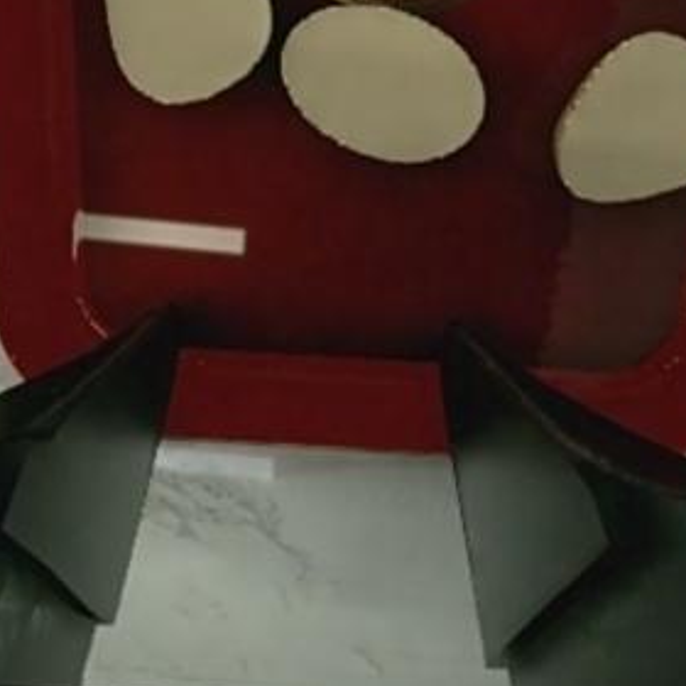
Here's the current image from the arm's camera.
1. Find the depth of the white chocolate at pixel (x=371, y=72). Use a full sentence.
The distance from the camera to the white chocolate at pixel (x=371, y=72) is 0.119 m.
2. In this picture, how far from the camera is pixel (x=89, y=153)? Use a full sentence.
The z-distance from the camera to pixel (x=89, y=153) is 0.139 m.
3. If I'm looking through this camera, how far away is pixel (x=491, y=64)? Use a full sentence.
The estimated depth of pixel (x=491, y=64) from the camera is 0.131 m.
4. What distance separates pixel (x=336, y=172) from pixel (x=334, y=523)? Use a full sentence.
The direct distance between pixel (x=336, y=172) and pixel (x=334, y=523) works out to 0.096 m.
5. Is the separation between pixel (x=432, y=55) and the camera under 0.07 m? Write 1 for yes and 0 for no.
0
